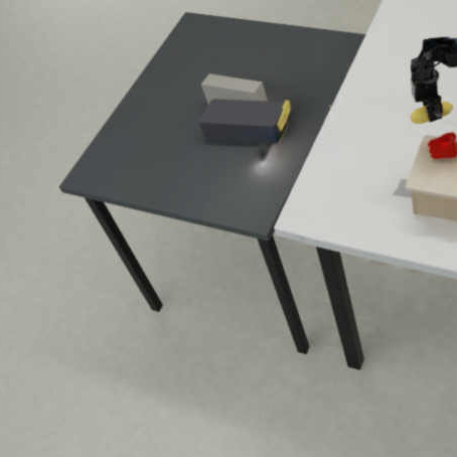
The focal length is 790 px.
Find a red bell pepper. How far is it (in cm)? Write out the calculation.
Position in the image: (447, 141)
Edges: (442, 134), (452, 157)
Span in pixels = sqrt((452 - 442)^2 + (157 - 134)^2) = 25 px
Actual span ≈ 5.2 cm
Depth = focal length * actual span / span in pixels = 790 * 5.2 / 25 = 164.3 cm
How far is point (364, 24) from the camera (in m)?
3.31
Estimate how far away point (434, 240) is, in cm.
169.5
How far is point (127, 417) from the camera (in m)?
2.39
